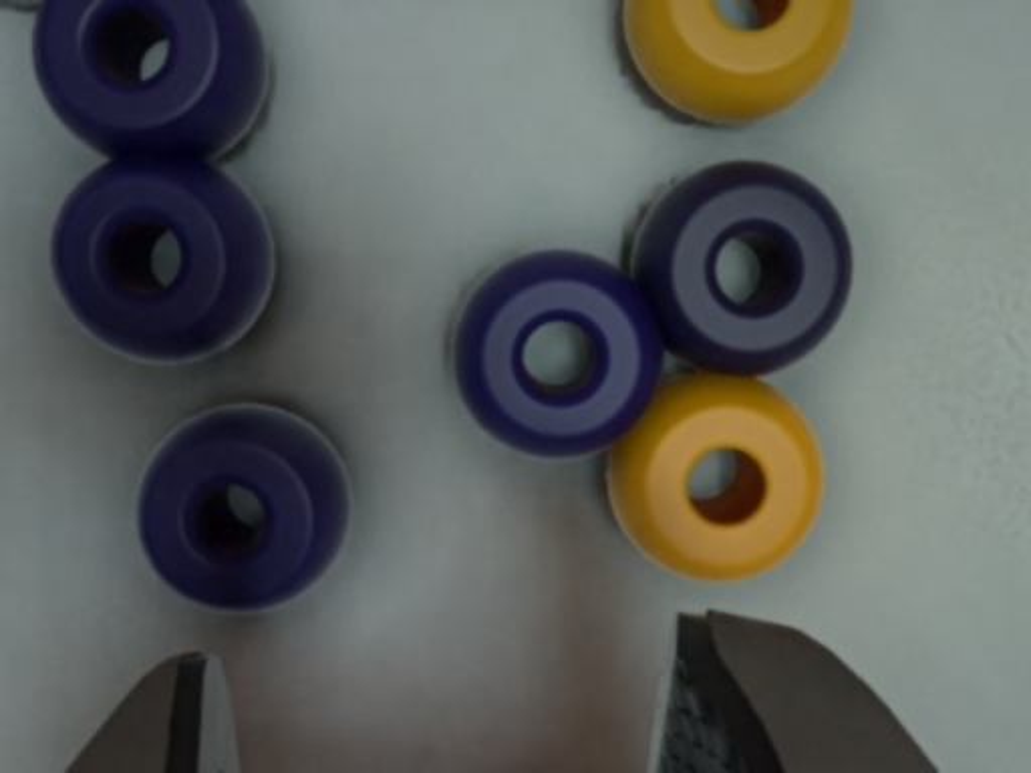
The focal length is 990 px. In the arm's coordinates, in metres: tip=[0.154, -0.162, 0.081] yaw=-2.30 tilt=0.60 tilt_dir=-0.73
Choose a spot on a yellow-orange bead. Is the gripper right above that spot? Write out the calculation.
Yellow-orange bead: pixel (788, 459)
Spot straight below the gripper: (469, 530)
Offset right in the image ≈ 0.044 m
Offset up in the image ≈ 0.014 m
Image right, in the arm's axes = (cos(yaw), sin(yaw)) = (cos(-2.30), sin(-2.30)) = (-0.666, -0.746)
Image up, in the arm's axes = (-sin(yaw), cos(yaw)) = (0.746, -0.666)
Move = offset right · image right + offset up · image up = 0.044 · (-0.666, -0.746) + 0.014 · (0.746, -0.666) = (-0.019, -0.042) m
Target = tip + move = (0.154, -0.162) + (-0.019, -0.042) = (0.135, -0.204) m
Length of the move = √((-0.019)² + (-0.042)²) = 0.046 m
Lined up (within 0.02 m)? 0.046 ≥ 0.02, so no
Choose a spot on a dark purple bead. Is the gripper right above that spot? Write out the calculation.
Dark purple bead: pixel (693, 323)
Spot straight below the gripper: (469, 530)
Offset right in the image ≈ 0.031 m
Offset up in the image ≈ 0.033 m
Image right, in the arm's axes = (cos(yaw), sin(yaw)) = (cos(-2.30), sin(-2.30)) = (-0.666, -0.746)
Image up, in the arm's axes = (-sin(yaw), cos(yaw)) = (0.746, -0.666)
Move = offset right · image right + offset up · image up = 0.031 · (-0.666, -0.746) + 0.033 · (0.746, -0.666) = (0.004, -0.045) m
Target = tip + move = (0.154, -0.162) + (0.004, -0.045) = (0.158, -0.207) m
Length of the move = √(0.004² + (-0.045)²) = 0.045 m
Lined up (within 0.02 m)? 0.045 ≥ 0.02, so no
